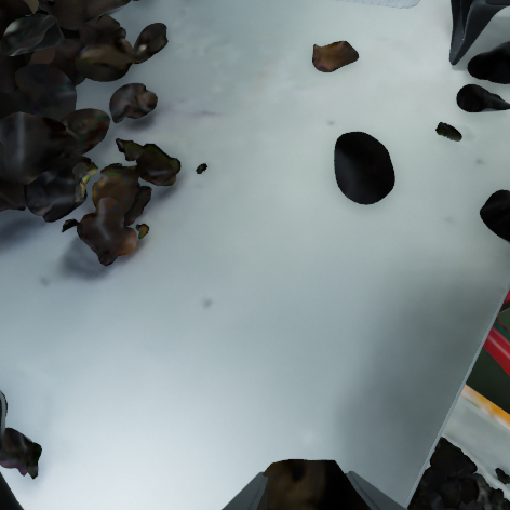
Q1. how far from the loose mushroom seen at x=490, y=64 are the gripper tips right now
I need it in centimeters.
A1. 32.4 centimeters

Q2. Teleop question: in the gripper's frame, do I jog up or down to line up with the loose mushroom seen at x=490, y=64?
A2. up

